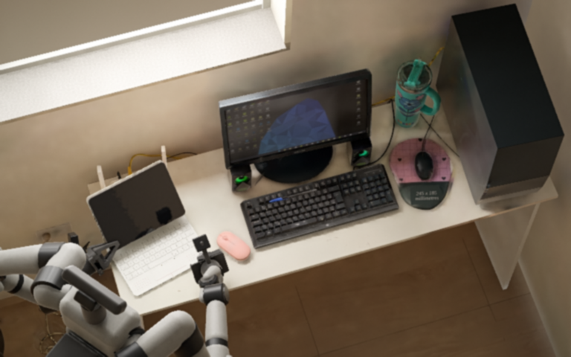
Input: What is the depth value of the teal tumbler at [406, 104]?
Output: 4.48 metres
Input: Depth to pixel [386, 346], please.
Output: 5.12 metres
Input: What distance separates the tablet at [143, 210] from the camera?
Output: 4.37 metres
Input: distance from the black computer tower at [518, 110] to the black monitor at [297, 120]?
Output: 0.64 metres
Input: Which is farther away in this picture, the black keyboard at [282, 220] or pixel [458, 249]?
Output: pixel [458, 249]
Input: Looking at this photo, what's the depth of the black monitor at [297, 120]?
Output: 4.36 metres
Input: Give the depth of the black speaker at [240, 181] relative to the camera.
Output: 4.47 metres
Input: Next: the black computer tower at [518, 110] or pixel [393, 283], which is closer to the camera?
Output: the black computer tower at [518, 110]
